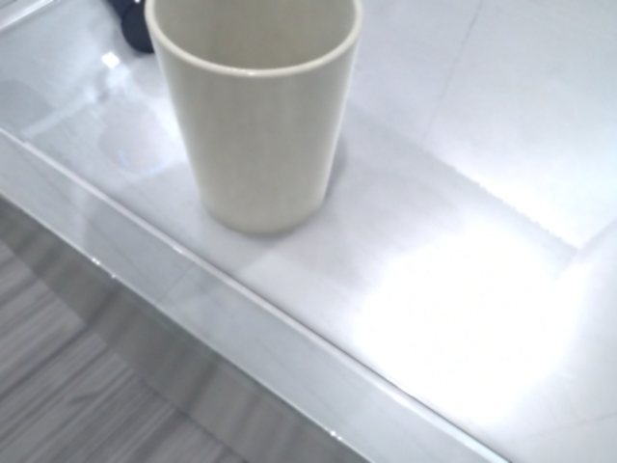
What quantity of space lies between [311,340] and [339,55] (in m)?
0.13

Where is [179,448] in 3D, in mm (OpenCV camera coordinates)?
(-272, 457, 930)

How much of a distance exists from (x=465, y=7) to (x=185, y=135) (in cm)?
30.7

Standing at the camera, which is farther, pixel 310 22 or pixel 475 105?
pixel 475 105

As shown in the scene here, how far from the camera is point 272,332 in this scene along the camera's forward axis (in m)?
0.21

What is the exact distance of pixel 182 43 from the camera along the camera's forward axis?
199 mm

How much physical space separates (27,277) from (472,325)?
1192mm

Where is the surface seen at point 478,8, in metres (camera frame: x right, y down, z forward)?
(0.148, -0.194, 0.383)

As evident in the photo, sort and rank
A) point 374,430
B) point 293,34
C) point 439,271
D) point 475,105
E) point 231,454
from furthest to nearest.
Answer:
point 231,454, point 475,105, point 439,271, point 293,34, point 374,430

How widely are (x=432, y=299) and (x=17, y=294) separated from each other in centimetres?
116.5

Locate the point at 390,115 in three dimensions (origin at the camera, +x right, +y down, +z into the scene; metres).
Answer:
(0.057, -0.080, 0.304)

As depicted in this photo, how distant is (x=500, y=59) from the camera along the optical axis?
34.6 centimetres

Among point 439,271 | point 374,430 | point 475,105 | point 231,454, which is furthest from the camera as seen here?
point 231,454

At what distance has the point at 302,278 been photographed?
23.4 cm

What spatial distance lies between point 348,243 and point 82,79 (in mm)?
216

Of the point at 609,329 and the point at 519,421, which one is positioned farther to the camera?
the point at 609,329

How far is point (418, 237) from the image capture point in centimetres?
25.2

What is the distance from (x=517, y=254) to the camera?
0.25 m

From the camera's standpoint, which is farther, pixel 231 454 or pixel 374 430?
pixel 231 454

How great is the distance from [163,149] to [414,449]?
216 millimetres

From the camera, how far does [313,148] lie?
19.4cm

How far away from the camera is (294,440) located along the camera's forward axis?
0.27 m

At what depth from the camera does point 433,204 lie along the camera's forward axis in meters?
0.27
